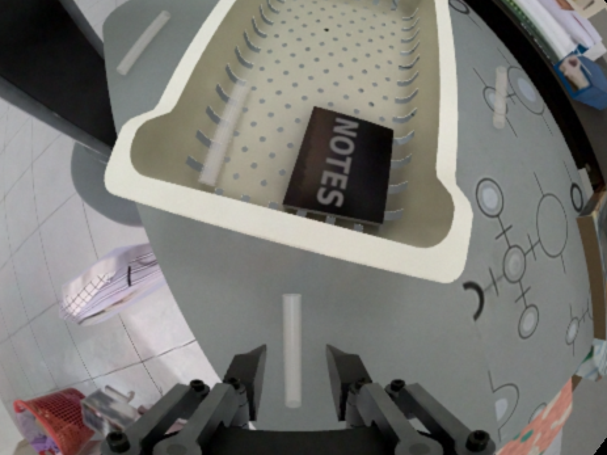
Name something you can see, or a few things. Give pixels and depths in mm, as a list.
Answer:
- lavender striped cloth (122,281): 645 mm
- red mesh laundry basket (70,400): 694 mm
- black notebook (334,175): 175 mm
- white plastic slotted basket (445,243): 107 mm

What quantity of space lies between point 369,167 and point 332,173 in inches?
1.06

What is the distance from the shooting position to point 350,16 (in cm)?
20.5

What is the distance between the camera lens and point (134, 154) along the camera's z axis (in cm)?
11.0

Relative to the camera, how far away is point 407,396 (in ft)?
0.21

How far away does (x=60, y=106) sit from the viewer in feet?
1.01

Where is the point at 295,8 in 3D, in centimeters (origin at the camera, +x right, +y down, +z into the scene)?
(-0.6, -22.7, 20.4)

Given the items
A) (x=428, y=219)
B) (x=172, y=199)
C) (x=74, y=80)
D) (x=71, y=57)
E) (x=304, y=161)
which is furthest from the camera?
(x=74, y=80)

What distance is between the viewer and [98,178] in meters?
0.63

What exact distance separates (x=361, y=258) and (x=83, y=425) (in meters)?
1.51

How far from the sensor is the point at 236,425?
7.5 cm

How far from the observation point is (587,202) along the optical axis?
195mm

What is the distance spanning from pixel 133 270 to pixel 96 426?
0.87 m

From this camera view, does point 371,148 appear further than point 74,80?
No

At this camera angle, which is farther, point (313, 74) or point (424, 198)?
point (313, 74)

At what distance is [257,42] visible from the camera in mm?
196

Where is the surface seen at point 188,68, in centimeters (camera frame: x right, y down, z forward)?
(-7.3, -10.1, 13.4)

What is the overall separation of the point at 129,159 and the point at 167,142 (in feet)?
0.12
